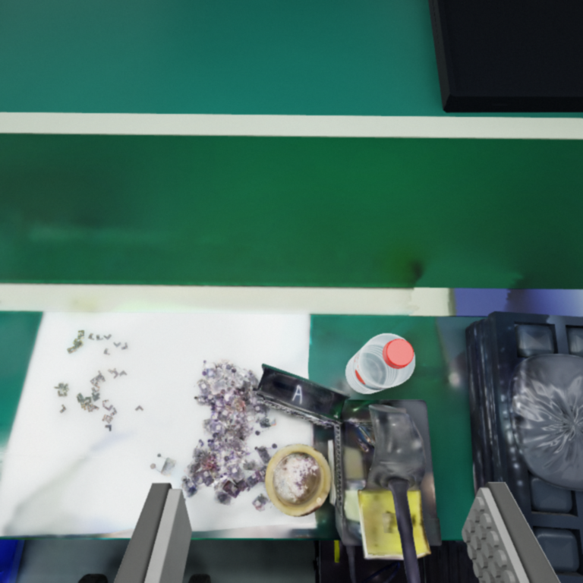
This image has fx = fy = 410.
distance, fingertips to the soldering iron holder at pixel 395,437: 414 mm.
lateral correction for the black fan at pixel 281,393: Left by 22 mm.
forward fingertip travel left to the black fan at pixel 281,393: 311 mm.
